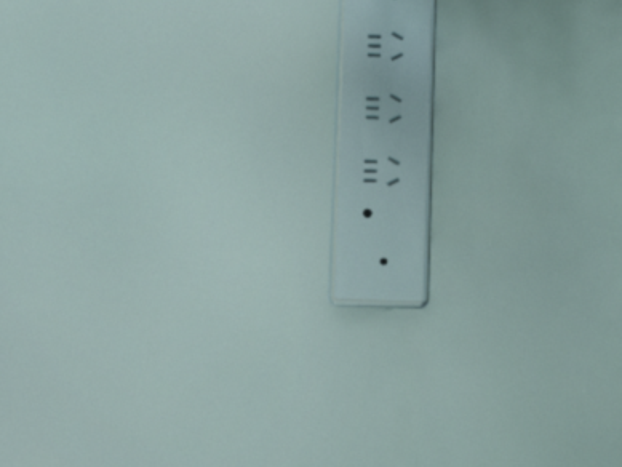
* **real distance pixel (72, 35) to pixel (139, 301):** 0.2 meters
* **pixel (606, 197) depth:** 2.3 meters
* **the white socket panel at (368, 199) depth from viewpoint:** 2.3 meters
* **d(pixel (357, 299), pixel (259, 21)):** 0.2 meters
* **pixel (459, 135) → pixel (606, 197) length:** 0.1 meters
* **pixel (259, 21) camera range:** 2.3 meters
